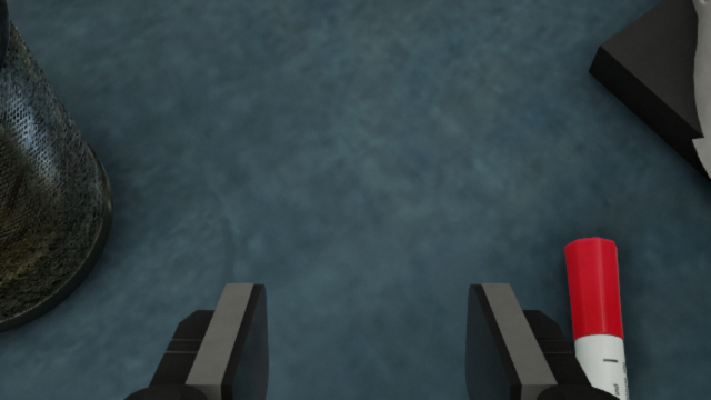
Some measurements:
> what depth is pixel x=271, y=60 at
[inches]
Close to 12.1 in.
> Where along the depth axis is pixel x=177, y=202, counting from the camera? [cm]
28.0 cm.
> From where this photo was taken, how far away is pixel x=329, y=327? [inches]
The depth is 10.2 in.
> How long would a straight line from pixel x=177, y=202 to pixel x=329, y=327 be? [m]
Around 0.071 m, point to point.
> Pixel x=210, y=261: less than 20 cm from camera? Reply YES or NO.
NO
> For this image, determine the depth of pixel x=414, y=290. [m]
Somewhere near 0.265 m.
